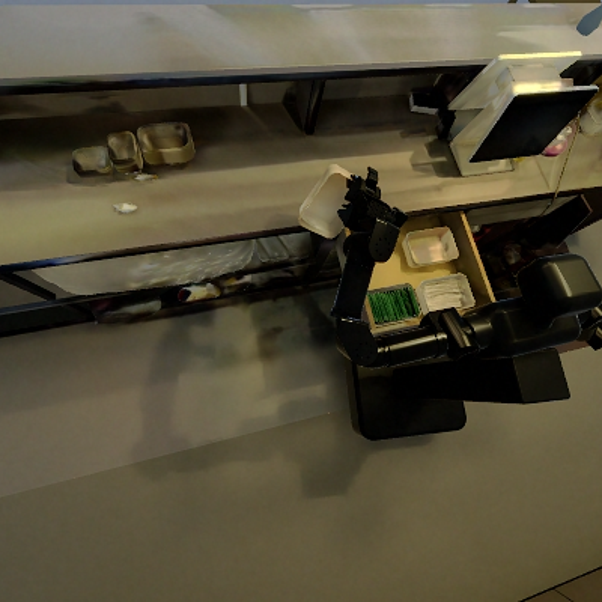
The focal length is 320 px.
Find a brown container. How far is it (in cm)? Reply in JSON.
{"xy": [170, 139], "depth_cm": 117.7}
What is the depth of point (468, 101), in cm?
131.4
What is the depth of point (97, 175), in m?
1.120
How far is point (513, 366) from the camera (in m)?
0.899
